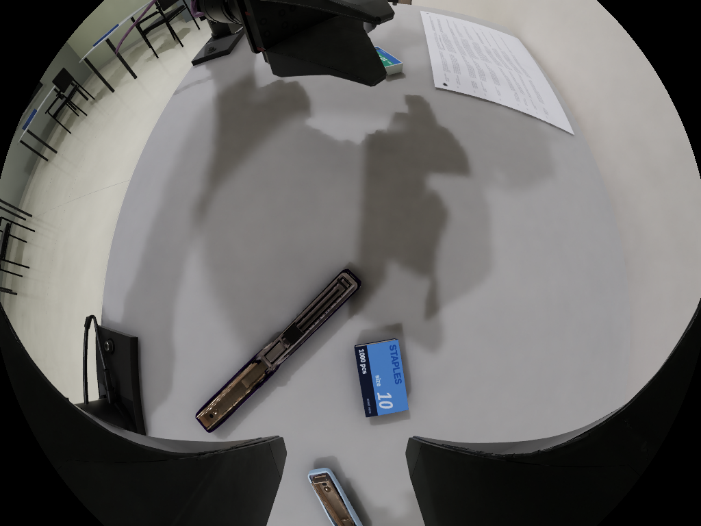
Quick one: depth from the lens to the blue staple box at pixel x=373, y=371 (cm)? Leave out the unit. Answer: 14.7
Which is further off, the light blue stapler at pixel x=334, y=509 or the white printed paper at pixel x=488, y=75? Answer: white printed paper
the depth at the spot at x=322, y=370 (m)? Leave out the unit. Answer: 0.162
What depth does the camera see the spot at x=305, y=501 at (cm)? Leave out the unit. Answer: 13.4
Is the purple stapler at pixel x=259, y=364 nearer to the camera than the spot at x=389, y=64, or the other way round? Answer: purple stapler at pixel x=259, y=364
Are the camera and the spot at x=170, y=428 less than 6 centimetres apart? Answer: no
